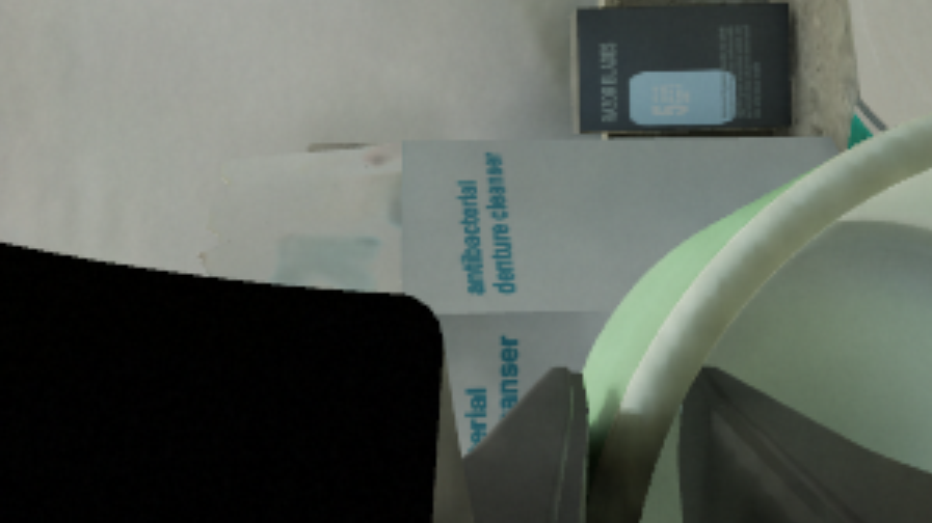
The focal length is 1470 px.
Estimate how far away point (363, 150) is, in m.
0.519
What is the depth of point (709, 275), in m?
0.102
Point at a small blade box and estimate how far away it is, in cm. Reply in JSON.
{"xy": [668, 79], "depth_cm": 58.9}
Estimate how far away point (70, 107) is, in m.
0.622
